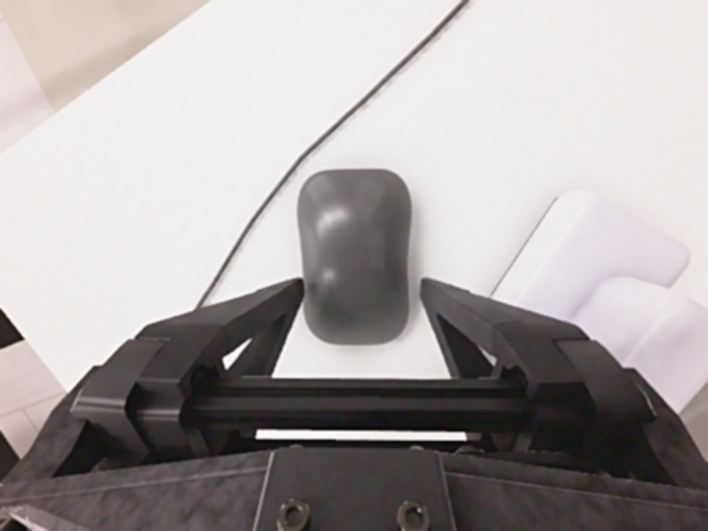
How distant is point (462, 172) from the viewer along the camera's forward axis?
183 mm

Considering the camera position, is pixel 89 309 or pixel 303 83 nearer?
pixel 303 83

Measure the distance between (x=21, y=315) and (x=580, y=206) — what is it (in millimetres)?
343

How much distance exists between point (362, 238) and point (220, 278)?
0.337 feet

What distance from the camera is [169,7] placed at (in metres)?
0.808

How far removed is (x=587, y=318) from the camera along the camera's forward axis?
151mm

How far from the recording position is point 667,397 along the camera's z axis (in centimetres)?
12.6

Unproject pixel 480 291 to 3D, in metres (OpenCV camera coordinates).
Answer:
(0.079, 0.016, 0.197)

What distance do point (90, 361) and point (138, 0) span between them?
101.7 cm

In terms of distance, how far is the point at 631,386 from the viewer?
0.242 feet

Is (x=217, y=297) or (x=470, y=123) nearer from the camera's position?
(x=470, y=123)

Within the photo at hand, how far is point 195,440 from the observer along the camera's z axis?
0.085 meters

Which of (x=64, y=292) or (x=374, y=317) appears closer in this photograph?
(x=374, y=317)

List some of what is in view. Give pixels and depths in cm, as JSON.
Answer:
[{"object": "mouse", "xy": [338, 224], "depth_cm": 15.5}, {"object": "cable", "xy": [289, 172], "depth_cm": 18.3}]

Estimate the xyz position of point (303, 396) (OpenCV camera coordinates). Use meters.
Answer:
(-0.014, 0.036, 0.086)

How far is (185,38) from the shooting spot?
0.570 ft

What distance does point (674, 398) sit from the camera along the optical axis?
12.6cm

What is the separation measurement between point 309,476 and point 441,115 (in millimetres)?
183
